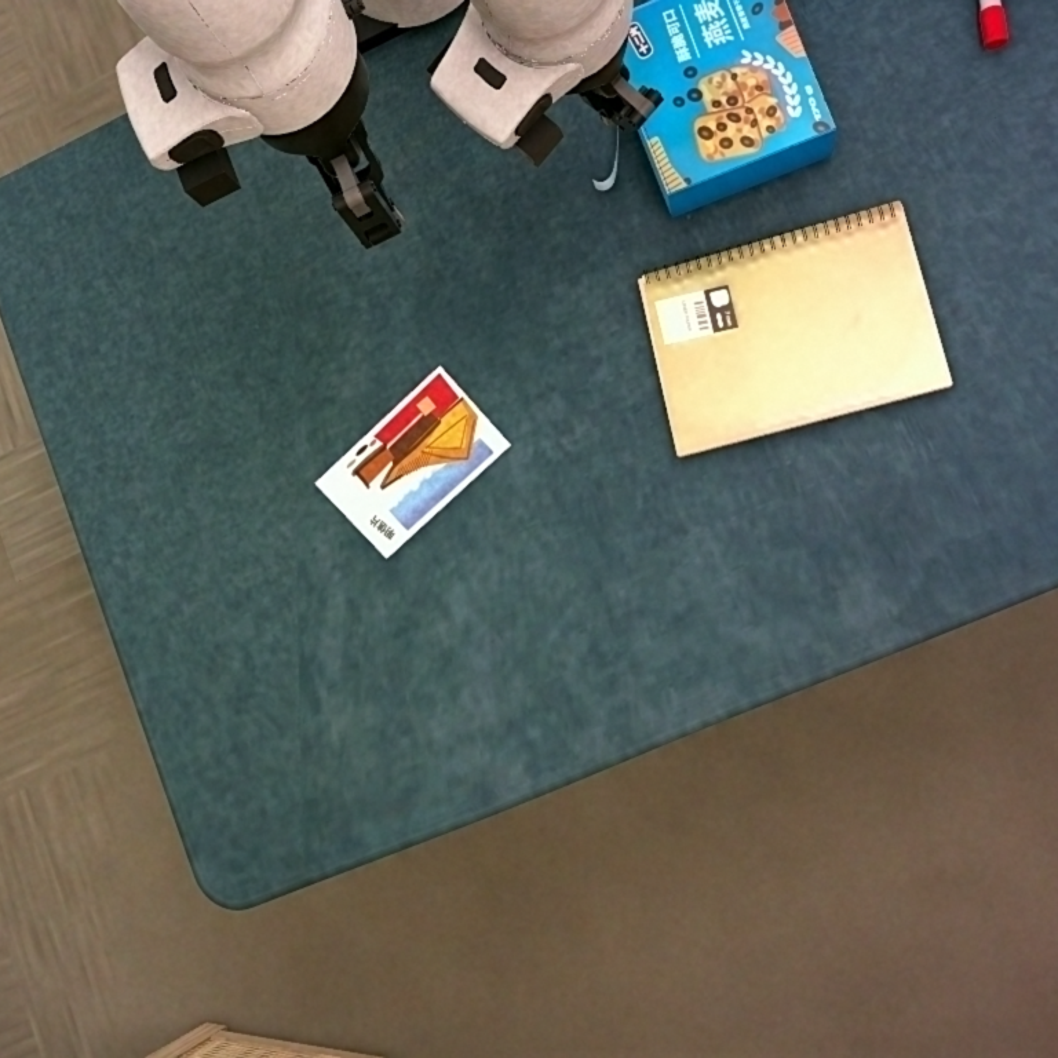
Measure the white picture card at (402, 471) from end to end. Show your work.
True size ≈ 14.5 cm
Edges: (349, 520), (475, 405)
Apparent size = √((475 - 349)² + (520 - 405)²) = 171 px
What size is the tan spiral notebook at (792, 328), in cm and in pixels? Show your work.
True size ≈ 21.3 cm
Edges: (657, 364), (926, 293)
Apparent size = √((926 - 657)² + (364 - 293)²) = 278 px
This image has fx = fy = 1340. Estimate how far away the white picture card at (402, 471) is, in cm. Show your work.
Distance = focal length × true size / apparent size = 1340 × 14.5 / 171 = 113.6 cm
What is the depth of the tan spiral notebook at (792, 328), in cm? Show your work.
Distance = focal length × true size / apparent size = 1340 × 21.3 / 278 = 102.7 cm
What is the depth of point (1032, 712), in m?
1.674
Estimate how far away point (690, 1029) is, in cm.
173.1
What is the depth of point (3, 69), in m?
2.185
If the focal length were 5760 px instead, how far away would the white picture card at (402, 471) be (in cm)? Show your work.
Distance = focal length × true size / apparent size = 5760 × 14.5 / 171 = 488.4 cm
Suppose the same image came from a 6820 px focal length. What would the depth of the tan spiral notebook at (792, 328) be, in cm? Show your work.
Distance = focal length × true size / apparent size = 6820 × 21.3 / 278 = 522.5 cm
